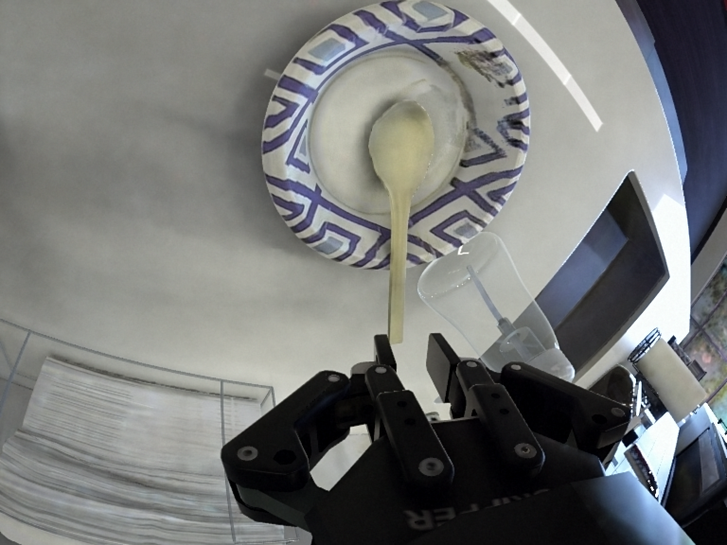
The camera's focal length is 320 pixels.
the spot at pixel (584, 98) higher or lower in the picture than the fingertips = higher
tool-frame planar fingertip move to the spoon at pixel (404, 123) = 2 millimetres right, then 126 millimetres up
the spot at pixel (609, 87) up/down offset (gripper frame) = 194 millimetres up
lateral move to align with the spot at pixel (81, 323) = 252 millimetres left
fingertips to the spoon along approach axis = 29 millimetres
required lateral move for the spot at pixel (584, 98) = right
